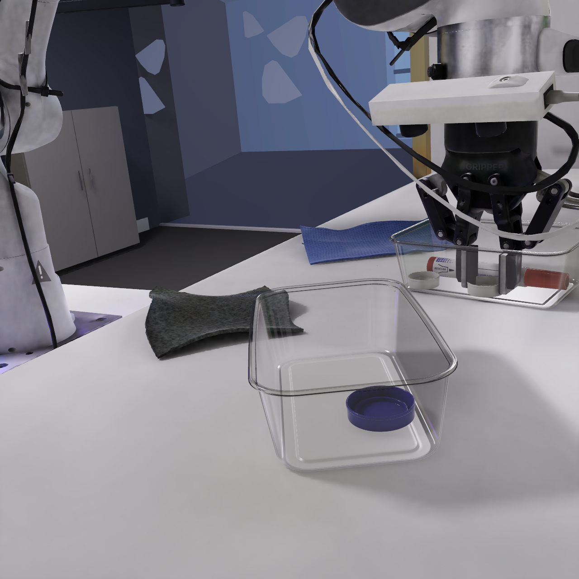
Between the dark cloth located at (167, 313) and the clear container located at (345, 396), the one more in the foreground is the clear container.
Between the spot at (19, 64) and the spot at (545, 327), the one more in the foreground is the spot at (545, 327).
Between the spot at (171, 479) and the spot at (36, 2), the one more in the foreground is the spot at (171, 479).
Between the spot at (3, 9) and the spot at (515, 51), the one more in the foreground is the spot at (515, 51).
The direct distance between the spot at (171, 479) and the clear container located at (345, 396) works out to 11 cm.
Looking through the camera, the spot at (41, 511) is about 33 cm away.
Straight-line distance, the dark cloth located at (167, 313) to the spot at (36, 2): 39 cm.
